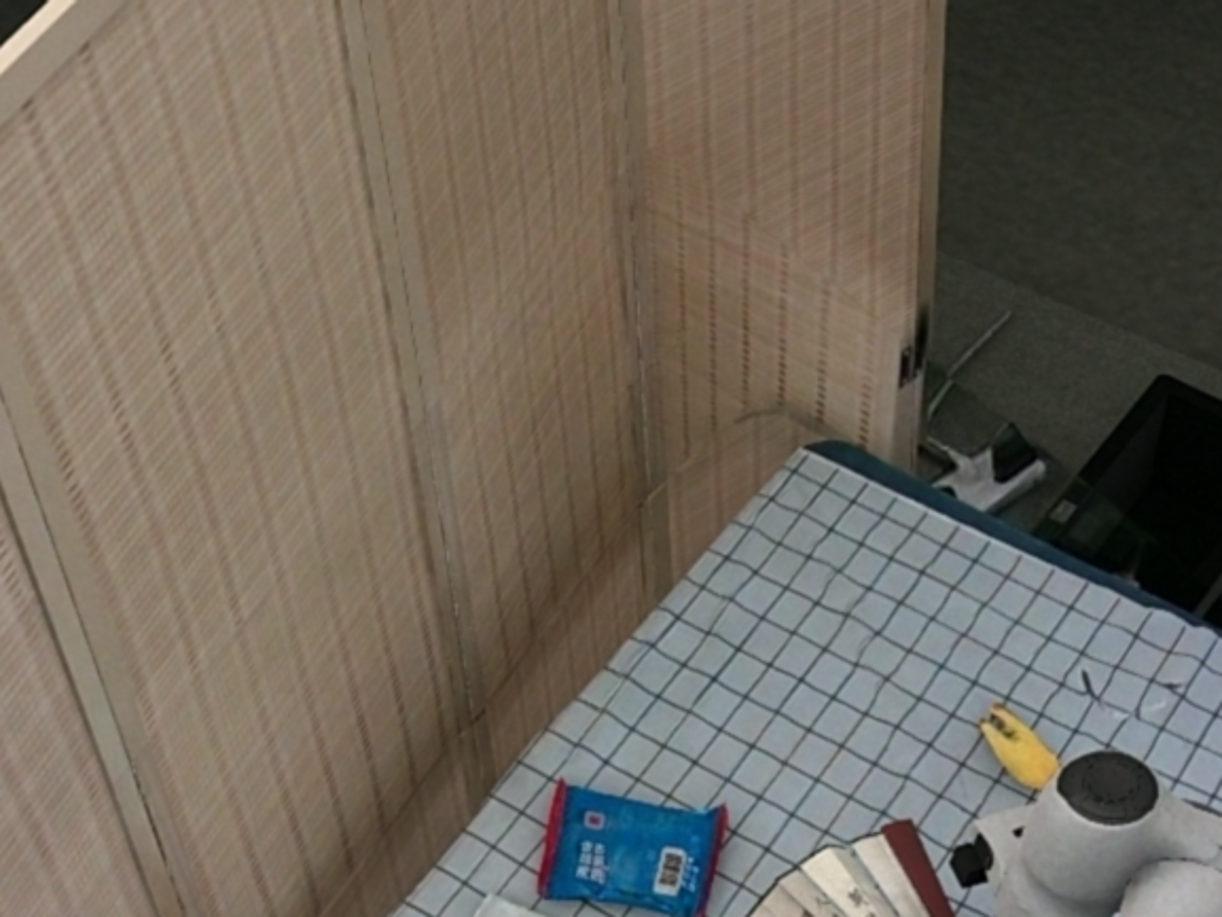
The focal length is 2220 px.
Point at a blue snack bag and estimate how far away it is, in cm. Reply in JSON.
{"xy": [602, 854], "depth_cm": 207.6}
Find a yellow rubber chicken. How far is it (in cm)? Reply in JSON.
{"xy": [1007, 744], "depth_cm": 215.2}
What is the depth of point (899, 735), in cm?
219.3
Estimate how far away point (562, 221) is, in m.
2.29
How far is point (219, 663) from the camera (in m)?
1.88
